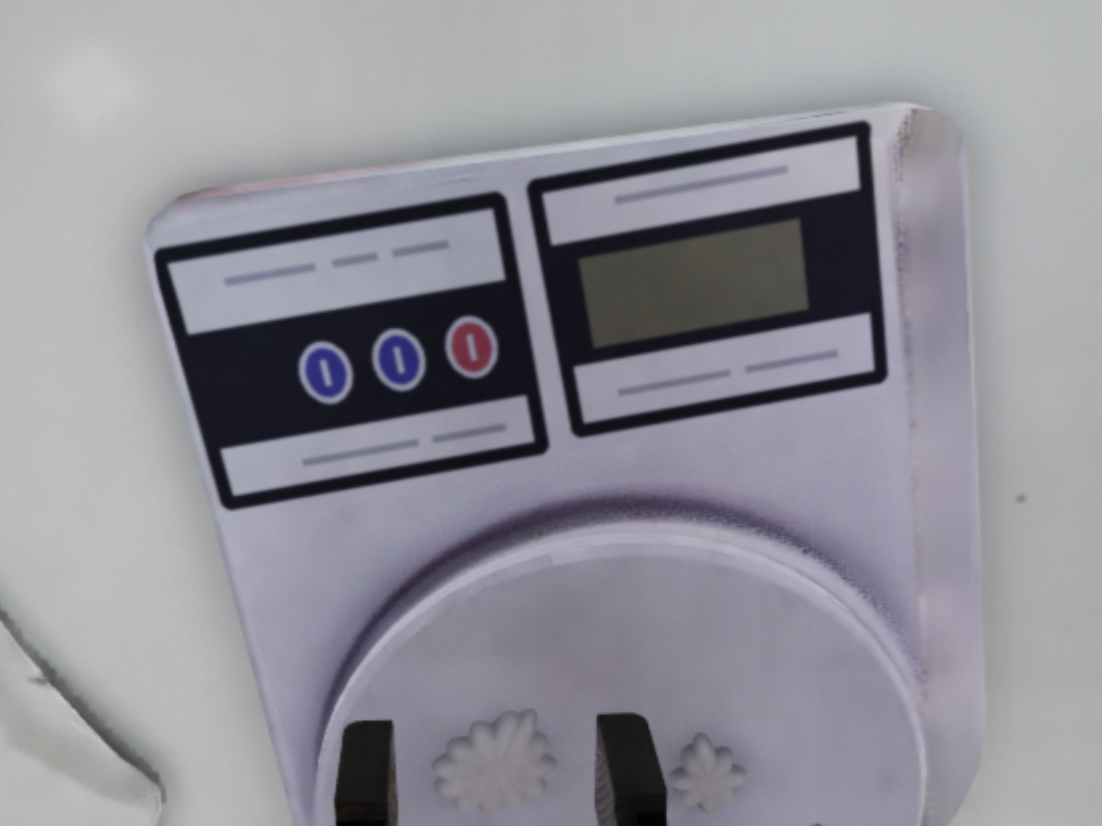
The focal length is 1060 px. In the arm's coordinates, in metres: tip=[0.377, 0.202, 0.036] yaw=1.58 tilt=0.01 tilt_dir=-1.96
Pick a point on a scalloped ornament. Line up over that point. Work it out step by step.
Scalloped ornament: pixel (486, 775)
Going straight down, the gripper lands at: (484, 592)
Error right in the picture ≈ 0.000 m
Error up in the picture ≈ -0.043 m
Picture right, in the arm's axes = (cos(yaw), sin(yaw)) = (cos(1.58), sin(1.58)) = (-0.009, 1.000)
Picture up, in the arm's axes = (-sin(yaw), cos(yaw)) = (-1.000, -0.009)
Move = error right * picture right + error up * picture up = 0.000 * (-0.009, 1.000) + (-0.043) * (-1.000, -0.009) = (0.043, 0.000) m
New position = tip + move = (0.377, 0.202) + (0.043, 0.000) = (0.420, 0.202) m
Distance to move = sqrt(0.043^2 + 0.000^2) = 0.043 m
Lined up to begin with (within 0.02 m)? 0.043 >= 0.02, so no
